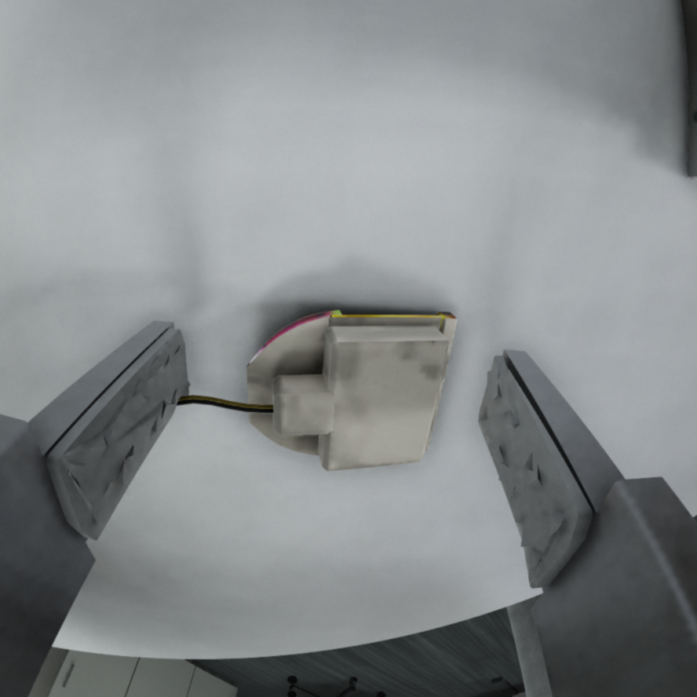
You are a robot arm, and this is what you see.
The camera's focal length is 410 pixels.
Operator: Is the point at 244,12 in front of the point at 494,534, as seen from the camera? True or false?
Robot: True
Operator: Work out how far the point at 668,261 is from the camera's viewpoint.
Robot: ~7.5 centimeters
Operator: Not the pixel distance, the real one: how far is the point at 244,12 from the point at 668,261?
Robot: ~10.8 centimeters
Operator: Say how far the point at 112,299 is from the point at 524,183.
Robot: ~9.6 centimeters
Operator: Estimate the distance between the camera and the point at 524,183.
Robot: ~7.2 centimeters
